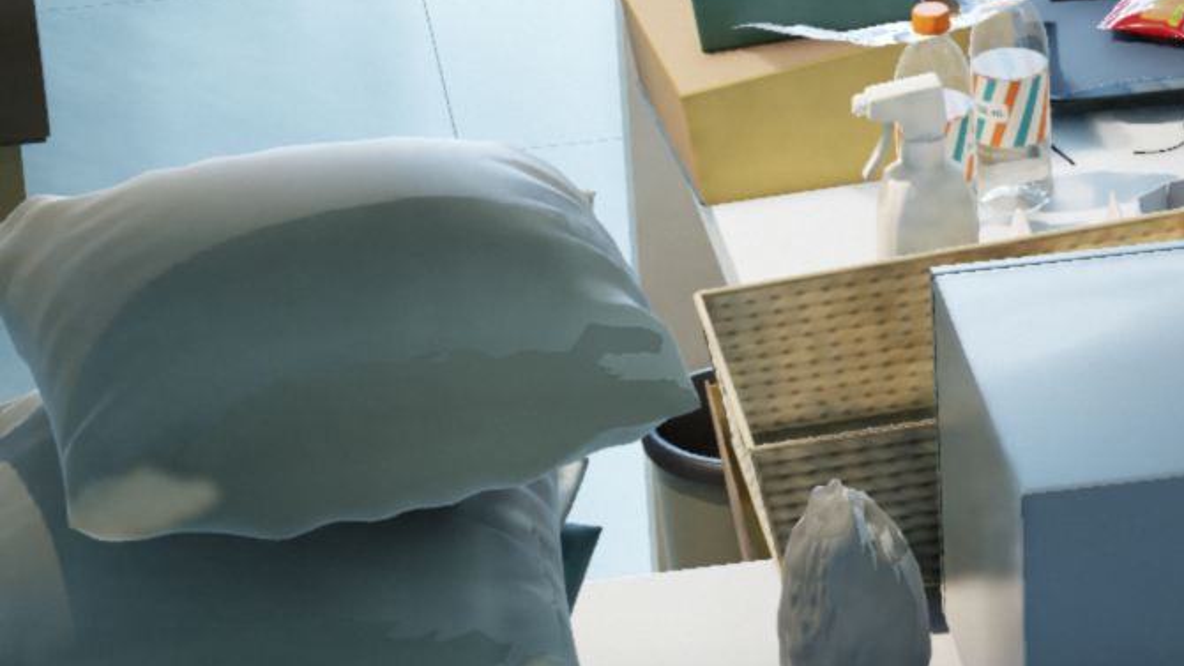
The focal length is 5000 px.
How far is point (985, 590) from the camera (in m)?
3.31
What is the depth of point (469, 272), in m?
2.93
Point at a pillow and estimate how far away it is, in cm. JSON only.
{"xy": [384, 308], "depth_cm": 290.6}
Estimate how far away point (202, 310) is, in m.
2.92
